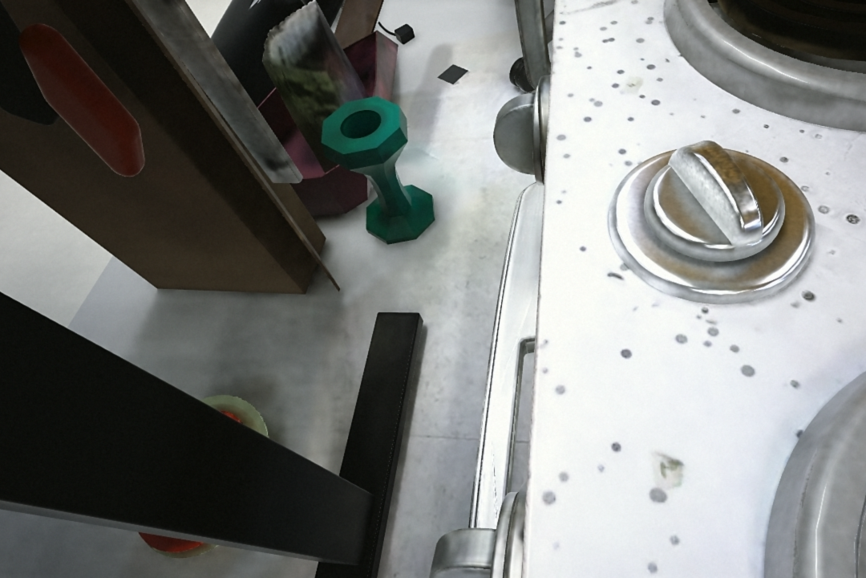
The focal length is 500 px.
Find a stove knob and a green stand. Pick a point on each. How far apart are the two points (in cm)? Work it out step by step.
Stove knob: pixel (711, 219), depth: about 12.9 cm
Green stand: pixel (372, 120), depth: about 78.7 cm
Gap across the image: about 35.0 cm
Depth gap = 78.7 - 12.9 = 65.8 cm
Straight-line distance = sqrt(gap across the image^2 + depth gap^2) = sqrt(35.0^2 + 65.8^2) = 74.5 cm
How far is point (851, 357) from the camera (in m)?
0.116
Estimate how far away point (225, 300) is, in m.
0.880
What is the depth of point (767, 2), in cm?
16.2
